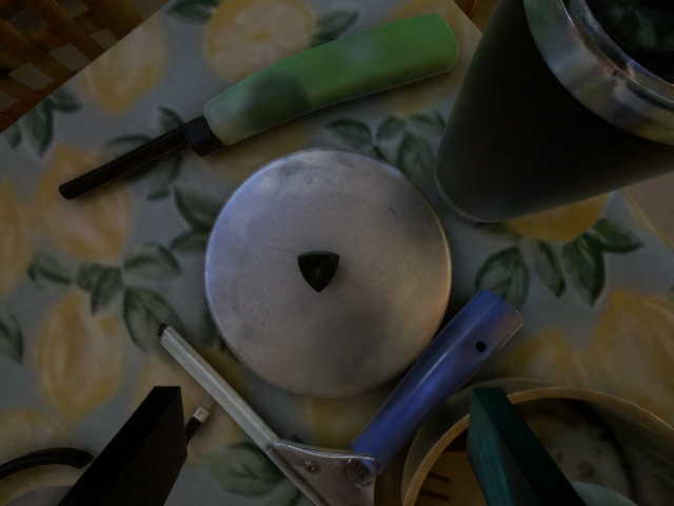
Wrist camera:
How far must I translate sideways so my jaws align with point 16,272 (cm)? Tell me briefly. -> Close to 22.6 centimetres to the left.
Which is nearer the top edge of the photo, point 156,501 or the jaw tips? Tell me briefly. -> The jaw tips are nearer the top of the photo than point 156,501.
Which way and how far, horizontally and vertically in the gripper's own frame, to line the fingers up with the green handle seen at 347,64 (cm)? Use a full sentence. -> The gripper should go 0.9 centimetres to the right and 12.7 centimetres up.
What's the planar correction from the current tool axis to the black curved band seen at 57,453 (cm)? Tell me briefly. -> It's 18.0 centimetres to the left and 11.8 centimetres down.
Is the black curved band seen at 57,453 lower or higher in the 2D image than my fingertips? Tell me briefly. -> In the 2D image, the black curved band seen at 57,453 appears lower than the fingertips.
